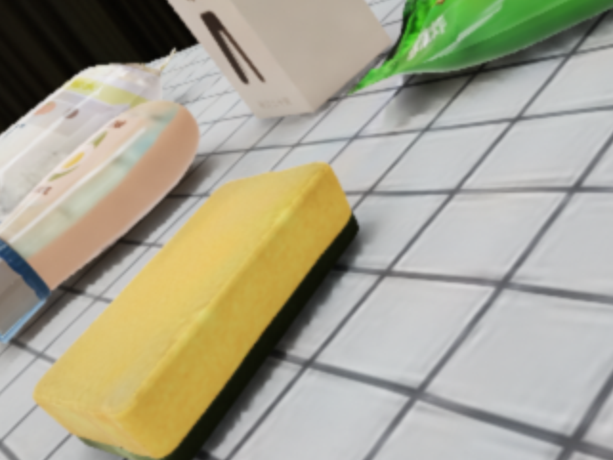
Q: How far does the yellow sponge at [123, 384] lie from the point of view of this shot? Give it in centimeters.
A: 22.5 cm.
Q: Kindly provide the distance between the yellow sponge at [123, 384] and the mayonnaise bottle at [73, 218]. Give it in centimeters.
A: 20.4 cm.
Q: The spot at [352, 436] and the mayonnaise bottle at [73, 218]: which one is nearer to the camera?
A: The spot at [352, 436].
Q: How far is the spot at [186, 226] to the spot at [58, 147]? Give it in centimeters.
A: 32.9 cm.
Q: camera to the spot at [295, 60] distance pls
Give it in centimeters.
A: 41.1 cm.
Q: How much farther from the viewer is the spot at [58, 147] than the spot at [37, 424]? Give it in centimeters.
A: 27.2 cm.
Q: Which has more distance from the camera: the spot at [235, 39] or the spot at [186, 226]?
A: The spot at [235, 39].
Q: How far does the camera sit from the spot at [367, 25]? Give it in centimeters.
A: 42.6 cm.
